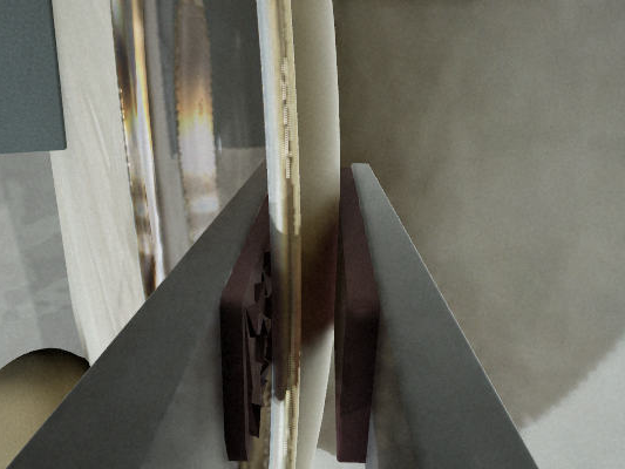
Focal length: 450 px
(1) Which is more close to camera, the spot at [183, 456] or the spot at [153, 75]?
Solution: The spot at [183, 456] is closer.
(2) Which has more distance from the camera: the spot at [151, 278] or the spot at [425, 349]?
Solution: That's the spot at [151, 278].
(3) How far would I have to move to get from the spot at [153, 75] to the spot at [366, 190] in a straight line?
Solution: About 270 mm, straight-line.
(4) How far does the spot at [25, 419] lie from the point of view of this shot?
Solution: Around 1611 mm.
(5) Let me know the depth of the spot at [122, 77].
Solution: I'd say 314 mm.
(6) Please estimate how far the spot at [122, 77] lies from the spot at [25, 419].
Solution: Roughly 1729 mm.
